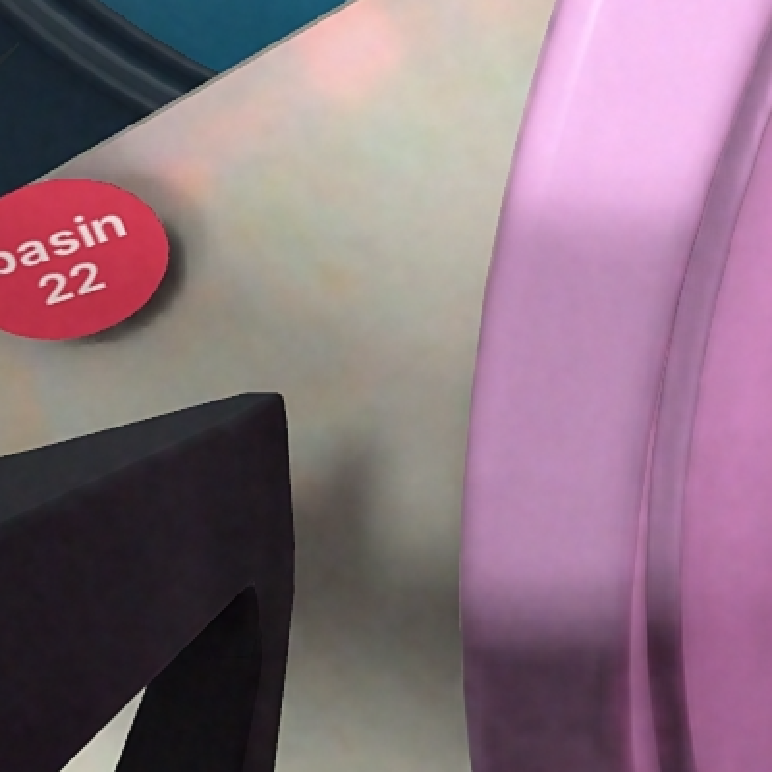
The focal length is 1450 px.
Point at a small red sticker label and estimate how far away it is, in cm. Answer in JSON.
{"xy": [51, 240], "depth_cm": 16.0}
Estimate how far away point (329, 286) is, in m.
0.171
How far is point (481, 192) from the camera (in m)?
0.167
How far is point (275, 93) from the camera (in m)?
0.163
